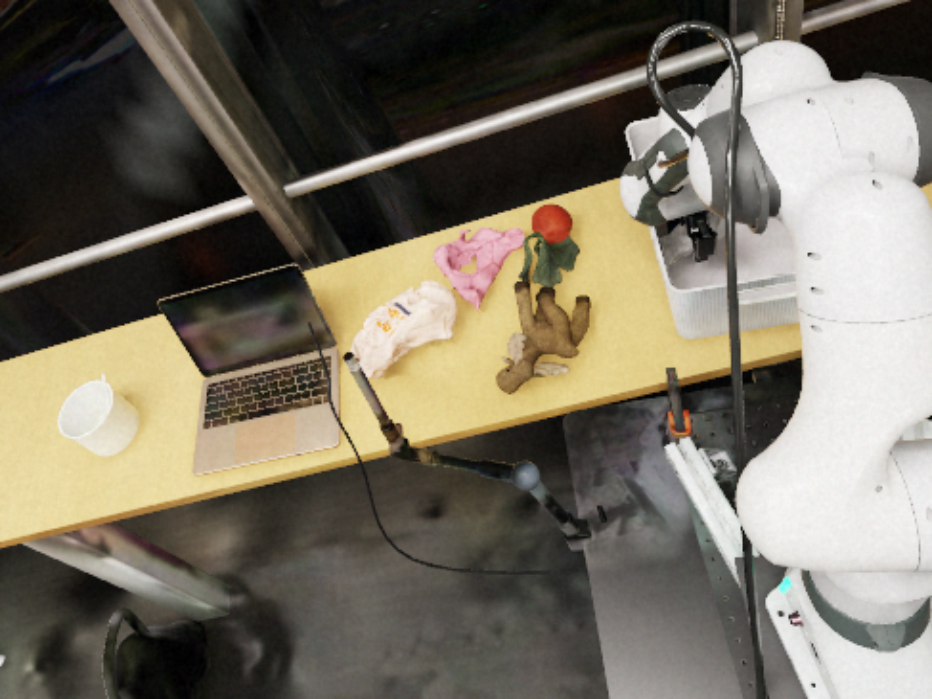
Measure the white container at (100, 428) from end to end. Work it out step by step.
Real size ≈ 15.7 cm
Edge pixels: (67, 398), (130, 440)
Size in the image = √((130 − 67)² + (440 − 398)²) = 76 px
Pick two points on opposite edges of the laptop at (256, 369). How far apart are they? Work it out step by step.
Real size ≈ 34.9 cm
Edge pixels: (237, 277), (275, 461)
Size in the image = √((275 − 237)² + (461 − 277)²) = 188 px
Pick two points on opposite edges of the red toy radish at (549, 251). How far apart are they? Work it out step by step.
Real size ≈ 16.2 cm
Edge pixels: (541, 284), (562, 206)
Size in the image = √((562 − 541)² + (284 − 206)²) = 81 px
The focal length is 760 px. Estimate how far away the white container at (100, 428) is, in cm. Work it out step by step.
Distance = focal length × real size ÷ size in the image = 760 × 15.7 ÷ 76 = 157.0 cm
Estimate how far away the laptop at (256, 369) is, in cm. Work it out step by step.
Distance = focal length × real size ÷ size in the image = 760 × 34.9 ÷ 188 = 141.1 cm
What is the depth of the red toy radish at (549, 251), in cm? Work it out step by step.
Distance = focal length × real size ÷ size in the image = 760 × 16.2 ÷ 81 = 152.0 cm
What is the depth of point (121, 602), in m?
2.187
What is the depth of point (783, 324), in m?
1.243
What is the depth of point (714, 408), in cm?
118.8
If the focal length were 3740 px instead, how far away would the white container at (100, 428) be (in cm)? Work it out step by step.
Distance = focal length × real size ÷ size in the image = 3740 × 15.7 ÷ 76 = 772.6 cm
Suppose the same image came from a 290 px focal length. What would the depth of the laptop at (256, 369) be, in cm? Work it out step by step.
Distance = focal length × real size ÷ size in the image = 290 × 34.9 ÷ 188 = 53.8 cm
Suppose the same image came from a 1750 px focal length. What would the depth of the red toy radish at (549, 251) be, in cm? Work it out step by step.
Distance = focal length × real size ÷ size in the image = 1750 × 16.2 ÷ 81 = 350.0 cm
